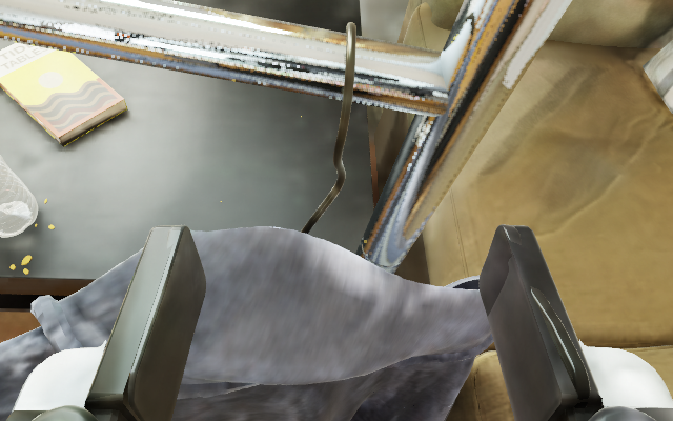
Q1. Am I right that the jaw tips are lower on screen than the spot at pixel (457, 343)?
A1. No.

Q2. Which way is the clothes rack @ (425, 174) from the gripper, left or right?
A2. Right for the clothes rack @ (425, 174).

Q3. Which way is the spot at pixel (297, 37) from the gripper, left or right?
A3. Left for the spot at pixel (297, 37).

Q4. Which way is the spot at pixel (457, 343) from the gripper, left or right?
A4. Right for the spot at pixel (457, 343).

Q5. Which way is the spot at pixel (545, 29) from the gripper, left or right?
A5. Right for the spot at pixel (545, 29).

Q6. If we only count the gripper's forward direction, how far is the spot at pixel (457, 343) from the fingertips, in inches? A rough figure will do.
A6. About 4 inches along the axis.

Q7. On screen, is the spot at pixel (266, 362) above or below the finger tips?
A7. In the photo, the spot at pixel (266, 362) is below the finger tips.

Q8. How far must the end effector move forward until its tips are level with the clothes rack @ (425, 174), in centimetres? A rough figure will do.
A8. About 6 centimetres.

